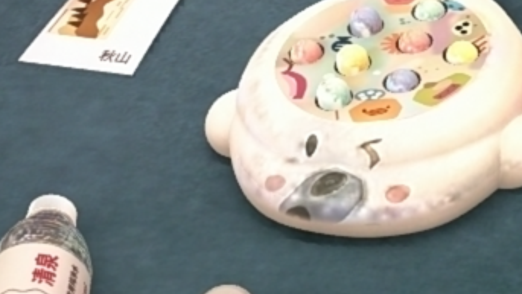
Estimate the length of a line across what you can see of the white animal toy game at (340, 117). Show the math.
Actual span ≈ 20.6 cm
Opposite edges: (233, 168), (520, 33)
Span in pixels = √((520 − 233)² + (168 − 33)²) = 317 px
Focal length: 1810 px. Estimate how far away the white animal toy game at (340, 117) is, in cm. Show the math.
Depth = focal length × actual span ÷ span in pixels = 1810 × 20.6 ÷ 317 = 117.6 cm
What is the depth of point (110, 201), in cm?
118.1
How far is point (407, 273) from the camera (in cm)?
108.1
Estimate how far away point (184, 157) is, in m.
1.21
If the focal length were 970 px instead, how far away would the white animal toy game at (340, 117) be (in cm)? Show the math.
Depth = focal length × actual span ÷ span in pixels = 970 × 20.6 ÷ 317 = 63.0 cm
